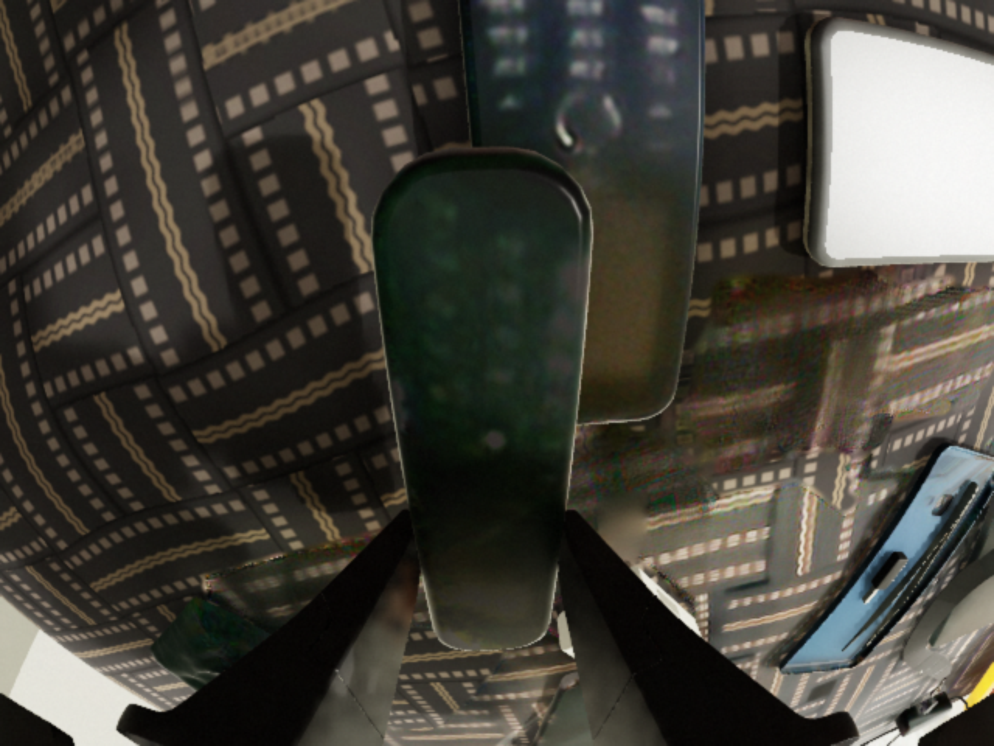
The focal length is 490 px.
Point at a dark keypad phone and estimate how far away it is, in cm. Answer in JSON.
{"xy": [465, 255], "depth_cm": 6.9}
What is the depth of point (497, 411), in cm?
8.3
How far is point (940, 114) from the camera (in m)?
0.089
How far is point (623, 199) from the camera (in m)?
0.112
